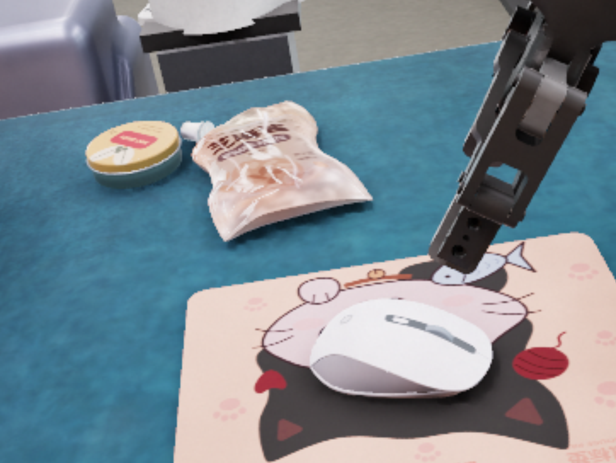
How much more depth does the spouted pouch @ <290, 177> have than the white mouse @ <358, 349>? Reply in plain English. The spouted pouch @ <290, 177> is more remote from the camera than the white mouse @ <358, 349> by 0.177 m.
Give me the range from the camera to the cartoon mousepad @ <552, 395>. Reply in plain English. The cartoon mousepad @ <552, 395> sits 0.476 m from the camera.
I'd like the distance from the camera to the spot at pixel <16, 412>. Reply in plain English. The range from the camera to the spot at pixel <16, 412> is 0.533 m.
